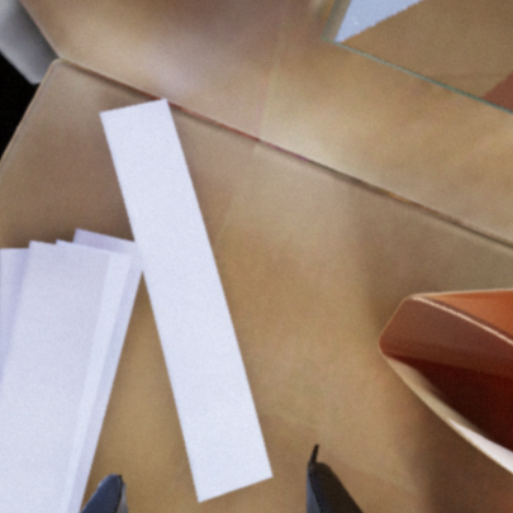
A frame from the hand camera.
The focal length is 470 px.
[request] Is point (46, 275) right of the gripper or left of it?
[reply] Left, no doubt.
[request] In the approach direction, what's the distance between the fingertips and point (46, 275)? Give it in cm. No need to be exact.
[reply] Roughly 4 cm ahead of the tips.
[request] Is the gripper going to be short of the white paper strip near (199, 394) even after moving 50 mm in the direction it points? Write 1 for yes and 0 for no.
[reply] 0
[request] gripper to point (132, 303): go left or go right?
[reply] Easy: left.
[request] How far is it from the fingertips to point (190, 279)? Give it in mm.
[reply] Something like 48 mm.
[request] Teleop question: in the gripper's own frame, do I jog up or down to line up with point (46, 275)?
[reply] It's up.
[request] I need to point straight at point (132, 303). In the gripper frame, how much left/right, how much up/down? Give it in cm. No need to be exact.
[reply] Move the gripper 2 cm left and 2 cm up.
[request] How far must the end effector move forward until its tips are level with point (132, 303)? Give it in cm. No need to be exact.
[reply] Around 4 cm forward.
